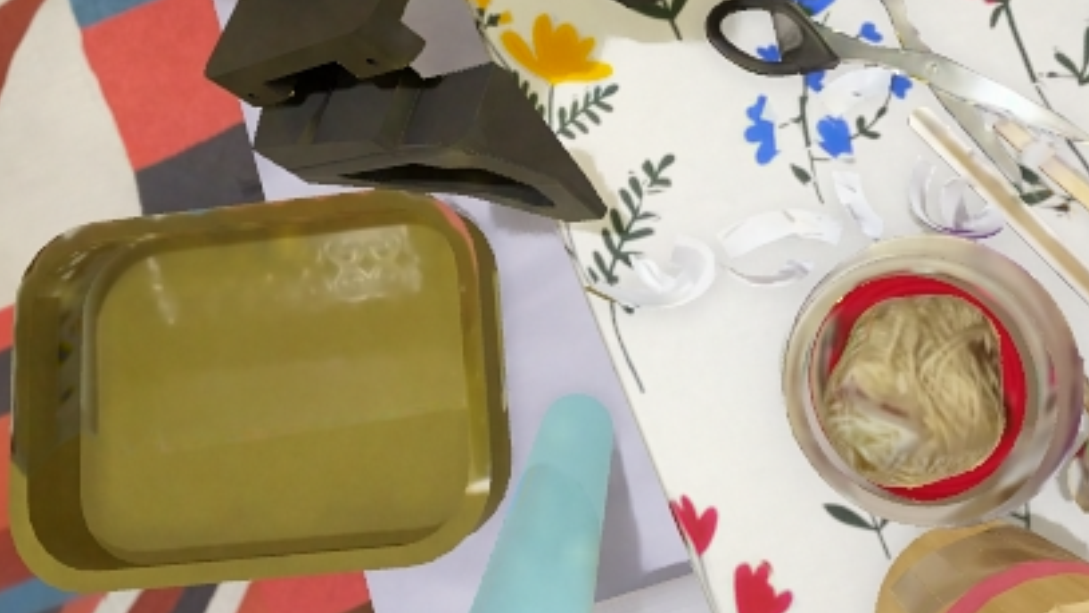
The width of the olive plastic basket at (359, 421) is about 0.253m.
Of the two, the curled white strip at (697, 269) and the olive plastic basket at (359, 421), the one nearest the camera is the curled white strip.
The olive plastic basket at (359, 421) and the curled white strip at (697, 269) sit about 0.277m from each other.
